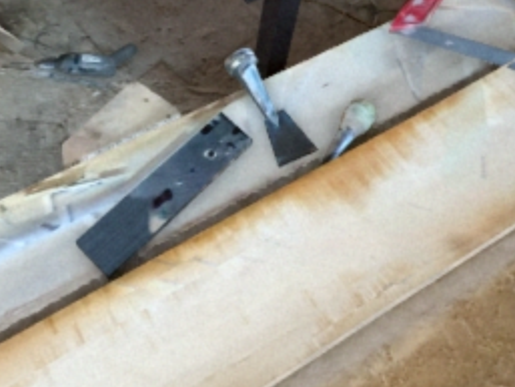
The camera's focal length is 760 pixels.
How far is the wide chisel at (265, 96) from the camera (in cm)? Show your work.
Actual span ≈ 17.5 cm
Edge pixels: (240, 50), (298, 158)
Span in pixels = √((298 - 240)² + (158 - 50)²) = 123 px
Depth = focal length · actual span / span in pixels = 760 · 17.5 / 123 = 108.1 cm
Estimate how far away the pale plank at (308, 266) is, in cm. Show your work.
Actual span ≈ 19.6 cm
Edge pixels: (269, 194), (347, 336)
Span in pixels = √((347 - 269)² + (336 - 194)²) = 162 px
Depth = focal length · actual span / span in pixels = 760 · 19.6 / 162 = 92.0 cm
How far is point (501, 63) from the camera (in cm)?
108.9
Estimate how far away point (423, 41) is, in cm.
113.7
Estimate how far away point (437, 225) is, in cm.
93.8
